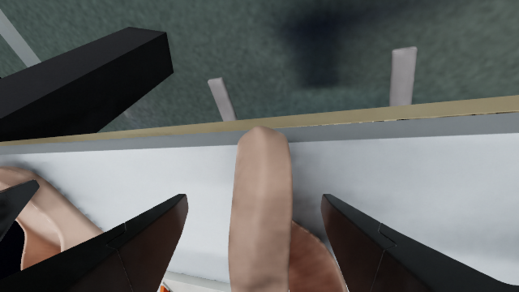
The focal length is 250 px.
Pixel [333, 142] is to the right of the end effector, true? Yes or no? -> yes
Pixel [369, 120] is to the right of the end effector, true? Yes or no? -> yes
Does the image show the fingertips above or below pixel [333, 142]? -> below
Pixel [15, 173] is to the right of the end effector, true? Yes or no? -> no
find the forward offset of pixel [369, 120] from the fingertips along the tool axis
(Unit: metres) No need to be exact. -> roughly 0.05 m
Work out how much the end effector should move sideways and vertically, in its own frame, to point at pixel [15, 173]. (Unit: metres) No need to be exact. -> left by 0.27 m and down by 0.07 m
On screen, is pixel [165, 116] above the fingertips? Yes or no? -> yes
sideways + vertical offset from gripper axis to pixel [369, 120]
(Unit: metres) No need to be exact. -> right by 0.08 m and up by 0.02 m
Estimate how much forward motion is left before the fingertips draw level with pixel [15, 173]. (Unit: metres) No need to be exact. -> roughly 0.13 m
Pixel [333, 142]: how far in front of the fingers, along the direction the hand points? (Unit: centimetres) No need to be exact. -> roughly 4 cm
